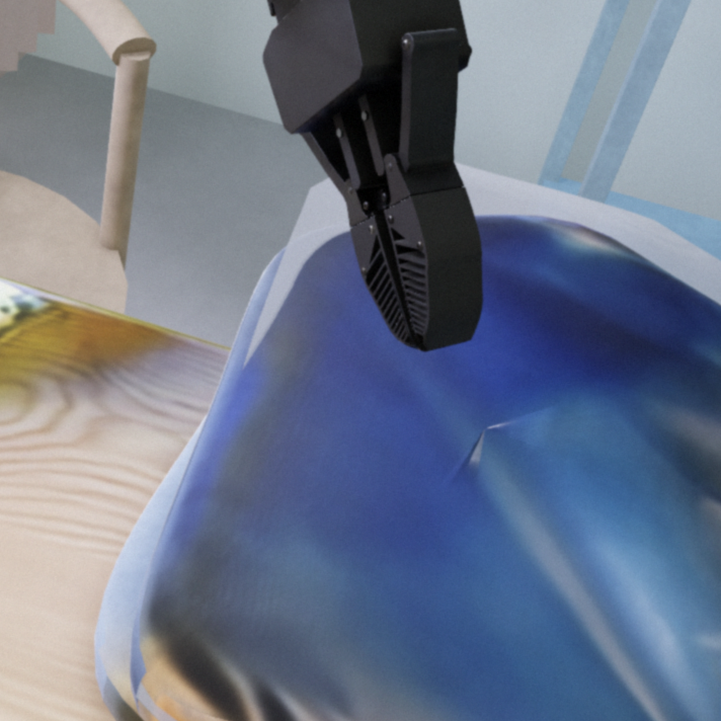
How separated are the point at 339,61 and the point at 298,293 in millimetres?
155

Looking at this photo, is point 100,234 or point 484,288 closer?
point 484,288

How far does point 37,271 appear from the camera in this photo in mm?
1118

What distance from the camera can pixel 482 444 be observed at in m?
0.501

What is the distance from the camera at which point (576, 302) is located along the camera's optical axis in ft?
1.891

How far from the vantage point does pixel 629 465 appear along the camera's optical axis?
506 mm

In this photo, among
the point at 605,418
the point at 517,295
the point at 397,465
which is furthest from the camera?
the point at 517,295

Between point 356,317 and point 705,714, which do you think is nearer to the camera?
point 705,714

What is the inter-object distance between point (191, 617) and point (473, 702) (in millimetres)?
109

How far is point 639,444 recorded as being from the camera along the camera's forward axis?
0.515m

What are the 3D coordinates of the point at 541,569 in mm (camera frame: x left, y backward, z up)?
(-72, -464, -84)

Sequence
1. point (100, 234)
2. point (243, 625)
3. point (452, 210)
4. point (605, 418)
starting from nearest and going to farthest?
point (243, 625)
point (452, 210)
point (605, 418)
point (100, 234)

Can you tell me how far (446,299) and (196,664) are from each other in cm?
17.3

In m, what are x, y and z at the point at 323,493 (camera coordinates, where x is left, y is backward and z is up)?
(0.016, -0.474, -0.056)

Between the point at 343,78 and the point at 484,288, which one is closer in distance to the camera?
the point at 343,78

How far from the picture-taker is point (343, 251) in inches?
23.46

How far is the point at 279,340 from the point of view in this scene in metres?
0.542

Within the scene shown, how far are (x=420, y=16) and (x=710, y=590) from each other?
0.263 m

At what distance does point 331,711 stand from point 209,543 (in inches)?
3.40

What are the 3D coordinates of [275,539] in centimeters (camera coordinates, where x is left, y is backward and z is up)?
(3.5, -45.6, -7.3)

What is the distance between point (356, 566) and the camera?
450 mm

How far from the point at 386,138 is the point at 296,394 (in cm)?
12.8

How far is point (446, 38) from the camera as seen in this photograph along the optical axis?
0.433 m
